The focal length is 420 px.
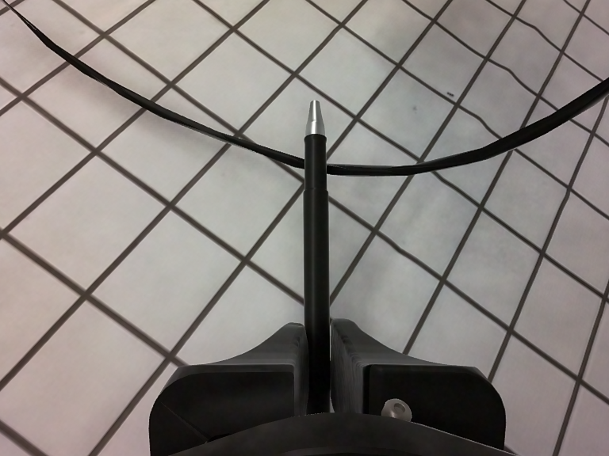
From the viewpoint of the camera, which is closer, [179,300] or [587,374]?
[179,300]

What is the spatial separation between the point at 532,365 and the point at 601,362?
0.127ft

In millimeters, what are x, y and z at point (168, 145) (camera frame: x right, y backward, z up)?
(-60, -187, 37)

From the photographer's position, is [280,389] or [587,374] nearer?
[280,389]

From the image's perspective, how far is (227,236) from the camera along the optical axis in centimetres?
17.9

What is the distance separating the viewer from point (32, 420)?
0.462 feet

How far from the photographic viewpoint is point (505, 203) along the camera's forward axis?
0.720 ft

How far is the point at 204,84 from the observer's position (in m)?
0.202

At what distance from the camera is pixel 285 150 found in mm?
200

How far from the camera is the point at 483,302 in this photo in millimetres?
197

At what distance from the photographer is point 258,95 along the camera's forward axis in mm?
207

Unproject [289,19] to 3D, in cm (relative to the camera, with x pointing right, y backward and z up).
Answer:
(-0.8, -22.8, 11.3)

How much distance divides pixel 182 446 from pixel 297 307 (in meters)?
0.105

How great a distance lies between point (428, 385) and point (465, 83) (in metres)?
0.215

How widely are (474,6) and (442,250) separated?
17.1 cm

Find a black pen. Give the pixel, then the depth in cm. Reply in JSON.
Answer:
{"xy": [314, 185], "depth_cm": 15.1}

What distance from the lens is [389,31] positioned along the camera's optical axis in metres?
0.243

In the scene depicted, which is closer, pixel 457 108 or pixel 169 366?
pixel 169 366
